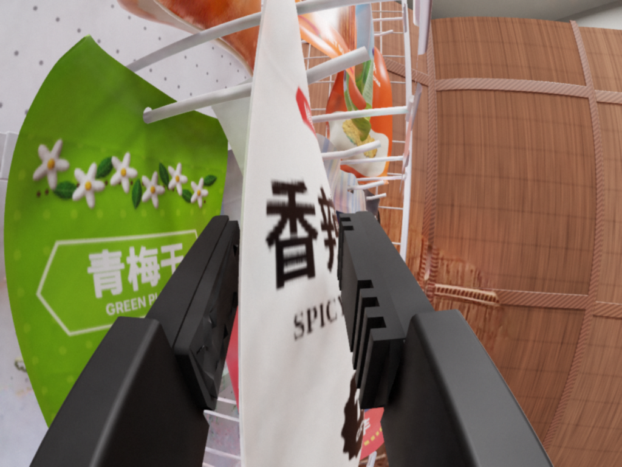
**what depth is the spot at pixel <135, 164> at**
4.6 in

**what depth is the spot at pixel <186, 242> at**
6.0 in

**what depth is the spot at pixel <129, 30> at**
10.6 in

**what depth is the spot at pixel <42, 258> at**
3.0 in

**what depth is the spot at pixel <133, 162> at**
4.6 in

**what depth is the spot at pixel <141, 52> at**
11.7 in

